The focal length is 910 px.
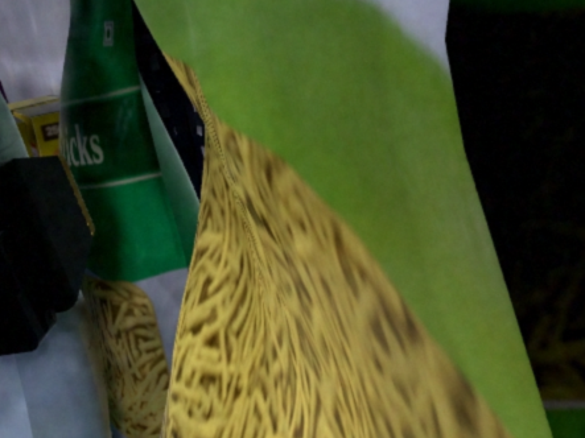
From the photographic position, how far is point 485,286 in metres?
0.034

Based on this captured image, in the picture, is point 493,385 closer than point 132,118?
Yes

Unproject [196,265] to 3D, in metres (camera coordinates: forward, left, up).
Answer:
(0.212, 0.022, -0.011)

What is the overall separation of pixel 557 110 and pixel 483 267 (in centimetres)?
14.0

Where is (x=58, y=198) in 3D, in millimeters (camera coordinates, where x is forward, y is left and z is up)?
(347, 87, 8)

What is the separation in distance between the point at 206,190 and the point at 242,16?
127 mm

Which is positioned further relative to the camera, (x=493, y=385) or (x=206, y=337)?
(x=206, y=337)

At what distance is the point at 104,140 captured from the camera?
42.2 cm

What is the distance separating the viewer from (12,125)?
449 millimetres

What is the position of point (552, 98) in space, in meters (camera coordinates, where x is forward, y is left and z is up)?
(0.166, -0.048, 0.022)

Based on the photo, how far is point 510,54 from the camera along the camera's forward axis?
17.4 cm

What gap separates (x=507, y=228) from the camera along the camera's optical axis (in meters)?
0.176

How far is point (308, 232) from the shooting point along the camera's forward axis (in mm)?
87

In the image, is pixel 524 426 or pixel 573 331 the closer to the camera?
pixel 524 426

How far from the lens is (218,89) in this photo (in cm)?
11.1

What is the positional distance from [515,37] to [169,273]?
286 mm

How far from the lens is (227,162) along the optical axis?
0.408 feet

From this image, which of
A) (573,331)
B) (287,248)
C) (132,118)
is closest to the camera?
(287,248)

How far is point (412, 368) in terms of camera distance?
0.189ft

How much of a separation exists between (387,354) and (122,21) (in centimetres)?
35.4

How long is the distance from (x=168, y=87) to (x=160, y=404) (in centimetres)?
34.8

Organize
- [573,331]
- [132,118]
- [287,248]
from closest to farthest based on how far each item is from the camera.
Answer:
[287,248], [573,331], [132,118]

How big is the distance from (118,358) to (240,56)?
38.9cm
